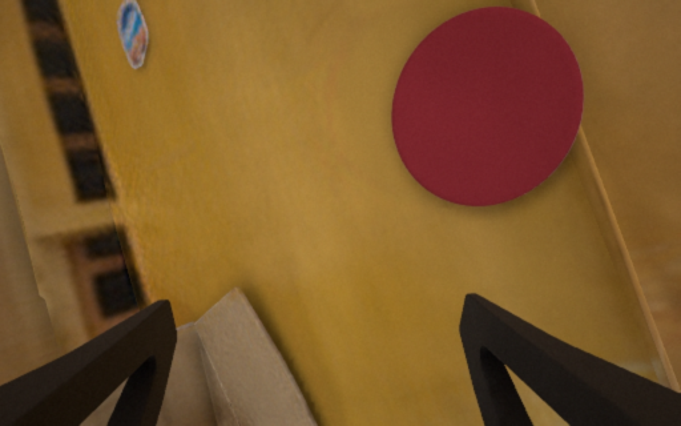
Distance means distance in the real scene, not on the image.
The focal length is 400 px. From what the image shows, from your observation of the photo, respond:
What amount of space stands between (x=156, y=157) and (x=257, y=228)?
15.8 centimetres

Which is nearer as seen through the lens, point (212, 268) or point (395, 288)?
point (395, 288)

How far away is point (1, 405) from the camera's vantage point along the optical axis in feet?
0.199

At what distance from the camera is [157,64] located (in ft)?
1.207

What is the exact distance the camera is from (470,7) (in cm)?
18.6

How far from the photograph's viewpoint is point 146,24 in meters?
0.369

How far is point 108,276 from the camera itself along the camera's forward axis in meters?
0.489

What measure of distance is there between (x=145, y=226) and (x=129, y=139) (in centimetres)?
9.4

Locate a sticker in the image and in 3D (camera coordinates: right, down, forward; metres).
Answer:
[132, 28], at (-0.197, -0.174, 0.382)

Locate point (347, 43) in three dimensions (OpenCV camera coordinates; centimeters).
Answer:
(0.4, -9.7, 23.2)

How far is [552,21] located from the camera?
0.693 feet

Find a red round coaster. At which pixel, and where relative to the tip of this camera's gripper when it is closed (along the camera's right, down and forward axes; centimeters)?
(467, 143), offset (6.6, -6.2, 7.6)

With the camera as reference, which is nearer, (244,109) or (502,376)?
(502,376)

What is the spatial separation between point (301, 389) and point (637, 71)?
288 mm

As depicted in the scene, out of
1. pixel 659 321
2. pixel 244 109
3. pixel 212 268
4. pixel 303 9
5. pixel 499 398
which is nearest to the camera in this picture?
pixel 499 398

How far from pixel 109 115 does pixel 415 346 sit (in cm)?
41.3

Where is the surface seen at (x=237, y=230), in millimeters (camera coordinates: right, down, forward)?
(-84, 15, 328)

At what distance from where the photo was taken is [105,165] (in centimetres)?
47.7

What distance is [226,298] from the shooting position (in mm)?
323
